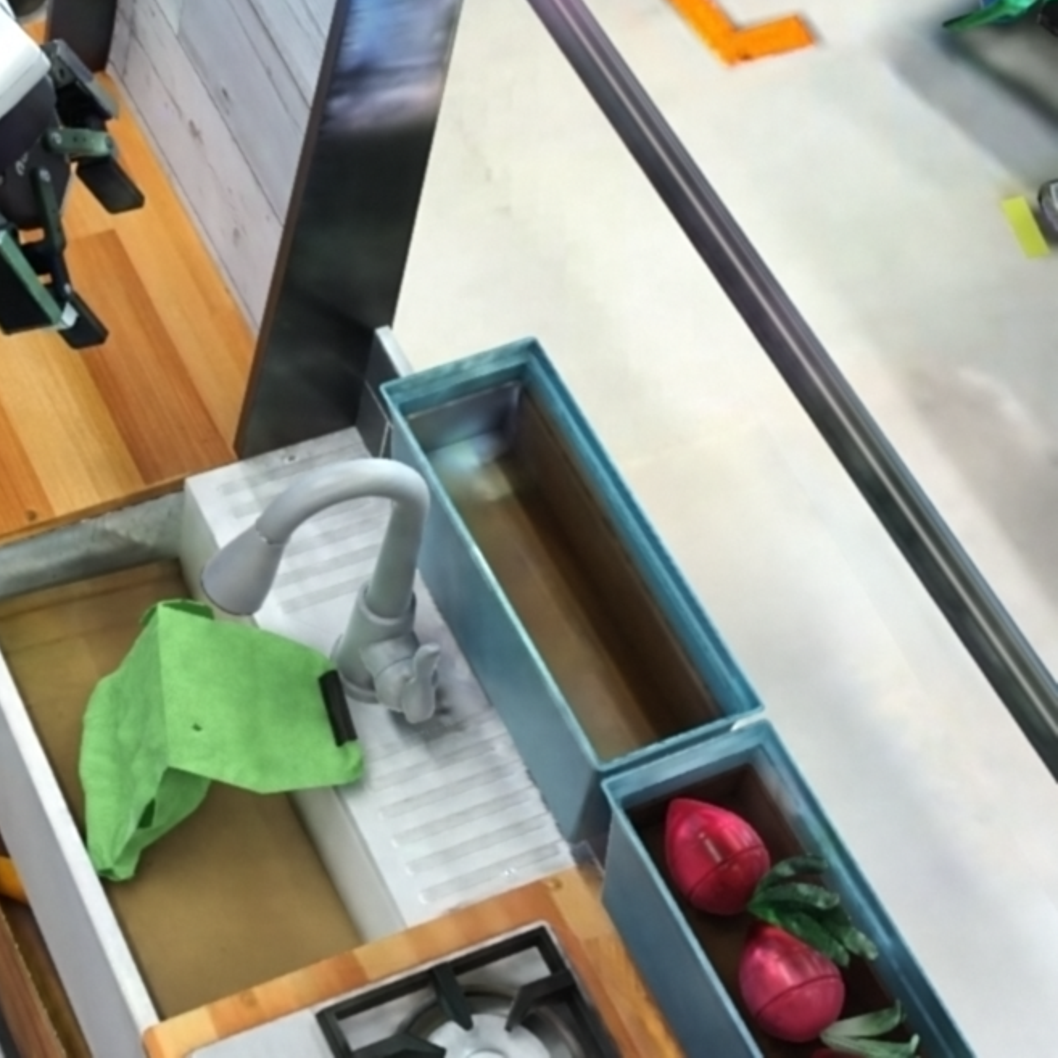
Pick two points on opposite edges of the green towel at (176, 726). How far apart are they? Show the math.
Physical size ≈ 16.3 cm
Opposite edges: (79, 769), (329, 660)
Size in the image = √((329 - 79)² + (769 - 660)²) = 273 px
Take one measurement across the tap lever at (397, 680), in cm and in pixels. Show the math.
Physical size ≈ 3.6 cm
Opposite edges: (375, 679), (437, 683)
Size in the image = √((437 - 375)² + (683 - 679)²) = 62 px
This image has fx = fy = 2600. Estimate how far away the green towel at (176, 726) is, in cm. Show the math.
Depth = focal length · physical size / size in the image = 2600 · 16.3 / 273 = 155.2 cm
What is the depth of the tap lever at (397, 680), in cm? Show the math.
Depth = focal length · physical size / size in the image = 2600 · 3.6 / 62 = 151.0 cm
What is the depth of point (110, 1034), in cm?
148.1
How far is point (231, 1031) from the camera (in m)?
1.396
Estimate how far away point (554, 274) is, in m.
2.485
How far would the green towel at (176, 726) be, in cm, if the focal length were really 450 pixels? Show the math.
Depth = focal length · physical size / size in the image = 450 · 16.3 / 273 = 26.9 cm
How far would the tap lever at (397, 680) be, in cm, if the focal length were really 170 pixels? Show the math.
Depth = focal length · physical size / size in the image = 170 · 3.6 / 62 = 9.9 cm
